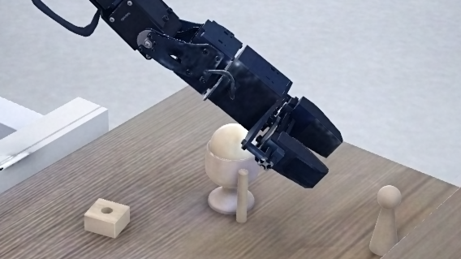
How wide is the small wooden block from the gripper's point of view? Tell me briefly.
The width of the small wooden block is 3.8 cm.
